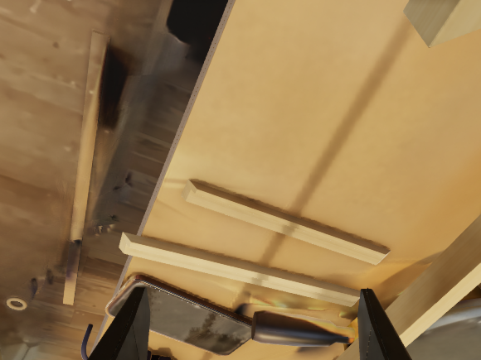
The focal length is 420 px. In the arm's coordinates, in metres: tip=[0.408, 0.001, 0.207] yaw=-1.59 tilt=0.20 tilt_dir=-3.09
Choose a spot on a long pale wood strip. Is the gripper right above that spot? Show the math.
Long pale wood strip: pixel (415, 307)
Where the gripper would land: (256, 47)
Gap right in the image ≈ 0.088 m
Gap up in the image ≈ -0.086 m
Image right, in the arm's axes = (cos(yaw), sin(yaw)) = (cos(-1.59), sin(-1.59)) = (-0.019, -1.000)
Image up, in the arm's axes = (-sin(yaw), cos(yaw)) = (1.000, -0.019)
Move = gap right × image right + gap up × image up = 0.088 × (-0.019, -1.000) + (-0.086) × (1.000, -0.019) = (-0.088, -0.086) m
Goal = tip + move = (0.408, 0.001) + (-0.088, -0.086) = (0.320, -0.085) m
Distance to move = √((-0.088)² + (-0.086)²) = 0.123 m
Lined up (within 0.02 m)? 0.123 ≥ 0.02, so no
